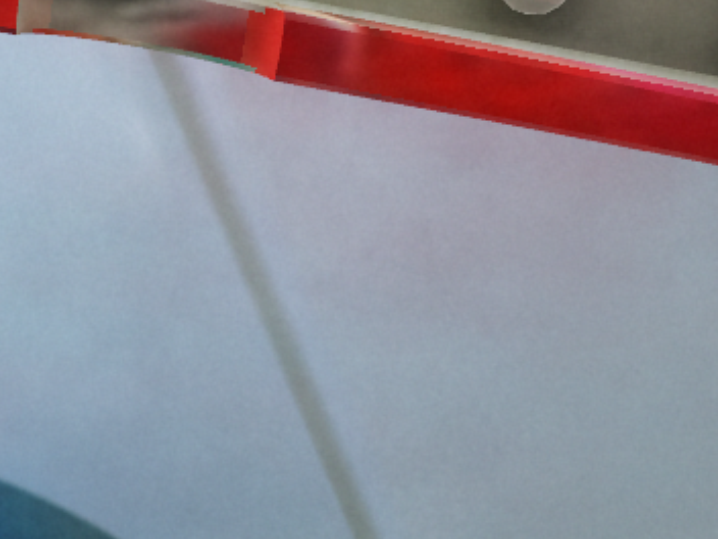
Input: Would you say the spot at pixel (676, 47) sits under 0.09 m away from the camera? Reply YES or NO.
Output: NO
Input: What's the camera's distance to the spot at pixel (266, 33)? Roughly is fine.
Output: 0.11 m.
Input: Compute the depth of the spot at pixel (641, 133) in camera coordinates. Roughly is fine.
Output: I'd estimate 0.11 m.
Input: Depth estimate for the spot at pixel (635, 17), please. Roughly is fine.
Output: Somewhere near 0.21 m.
